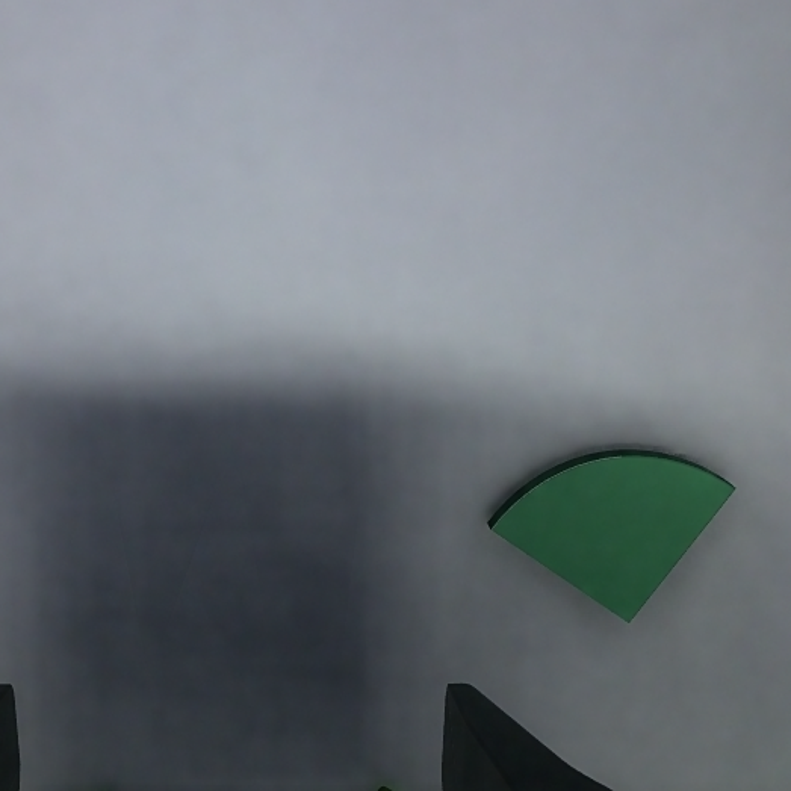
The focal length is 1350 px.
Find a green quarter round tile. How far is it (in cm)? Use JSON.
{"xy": [570, 519], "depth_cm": 19.7}
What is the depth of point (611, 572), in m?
0.20
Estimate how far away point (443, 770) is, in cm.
16.3
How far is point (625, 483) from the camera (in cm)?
19.6
